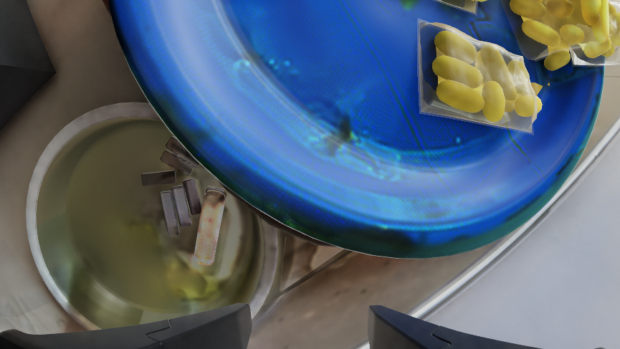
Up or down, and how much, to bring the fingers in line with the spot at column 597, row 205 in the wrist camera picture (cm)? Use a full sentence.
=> In the eye-in-hand camera, the up/down gap between the gripper's aim and the spot at column 597, row 205 is 1.7 centimeters up.
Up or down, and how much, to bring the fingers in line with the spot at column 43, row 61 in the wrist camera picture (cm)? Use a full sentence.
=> In the eye-in-hand camera, the up/down gap between the gripper's aim and the spot at column 43, row 61 is 12.5 centimeters up.
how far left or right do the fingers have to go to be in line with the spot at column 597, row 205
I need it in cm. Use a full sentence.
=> The arm's lateral step to align the jaws with the spot at column 597, row 205 is 20.1 centimeters right.
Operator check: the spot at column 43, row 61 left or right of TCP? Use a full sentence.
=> Horizontally, the spot at column 43, row 61 is offset from the gripper to the left.
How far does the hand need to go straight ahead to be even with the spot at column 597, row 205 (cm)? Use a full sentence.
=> To be level with the spot at column 597, row 205, the gripper must still advance 7.9 centimeters.
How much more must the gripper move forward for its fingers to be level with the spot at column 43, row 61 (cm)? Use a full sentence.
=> The forward distance from the fingertips along the approach axis to the spot at column 43, row 61 is 8.1 centimeters.
